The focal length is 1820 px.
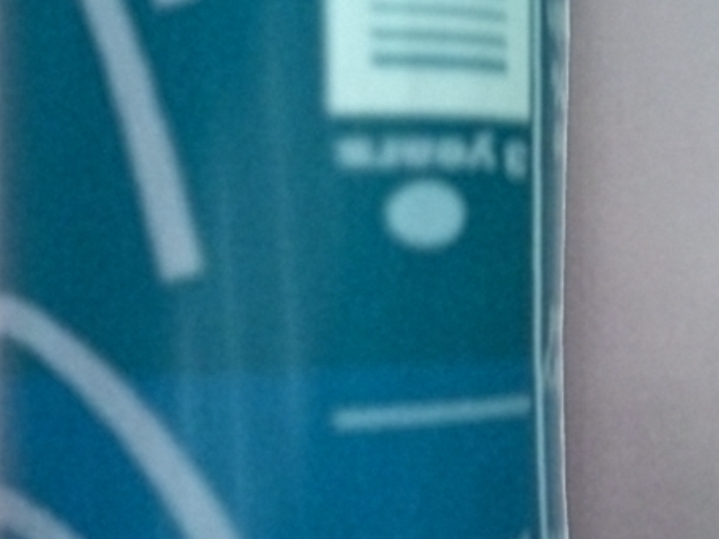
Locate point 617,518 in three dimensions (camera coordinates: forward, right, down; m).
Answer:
(0.146, 0.020, 0.020)

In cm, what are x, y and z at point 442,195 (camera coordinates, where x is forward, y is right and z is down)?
(10.9, 0.5, -0.4)

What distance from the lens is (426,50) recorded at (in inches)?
4.28

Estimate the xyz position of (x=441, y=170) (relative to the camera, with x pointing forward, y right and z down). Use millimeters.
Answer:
(109, 5, -6)

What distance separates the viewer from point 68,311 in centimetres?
11.1

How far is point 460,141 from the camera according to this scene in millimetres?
110

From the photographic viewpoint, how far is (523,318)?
11.4 centimetres

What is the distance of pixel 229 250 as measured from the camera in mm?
106

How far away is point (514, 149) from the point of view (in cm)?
11.4

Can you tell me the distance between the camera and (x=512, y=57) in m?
0.113

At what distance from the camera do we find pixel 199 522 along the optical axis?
4.22 inches

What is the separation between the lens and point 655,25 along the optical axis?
14.5cm
